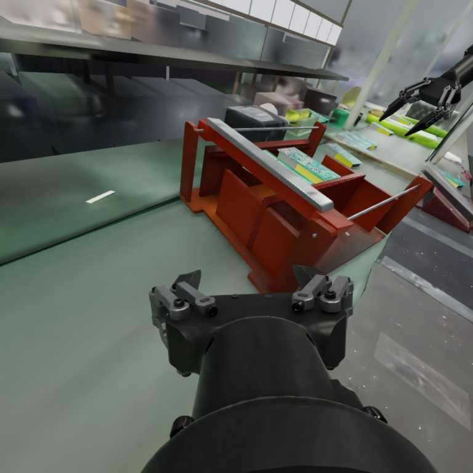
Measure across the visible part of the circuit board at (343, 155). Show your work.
Real span ≈ 16.0 cm
Opposite edges: (327, 145), (359, 165)
Span in pixels = √((359 − 327)² + (165 − 145)²) = 38 px
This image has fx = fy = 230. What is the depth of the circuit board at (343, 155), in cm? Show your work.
Distance from the camera = focal length × real span ÷ span in pixels = 230 × 16.0 ÷ 38 = 96.8 cm
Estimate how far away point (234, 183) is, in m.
0.430
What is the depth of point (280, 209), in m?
0.413
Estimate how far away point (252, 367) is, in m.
0.066
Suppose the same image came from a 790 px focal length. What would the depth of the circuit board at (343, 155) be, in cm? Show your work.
Distance from the camera = focal length × real span ÷ span in pixels = 790 × 16.0 ÷ 38 = 332.6 cm
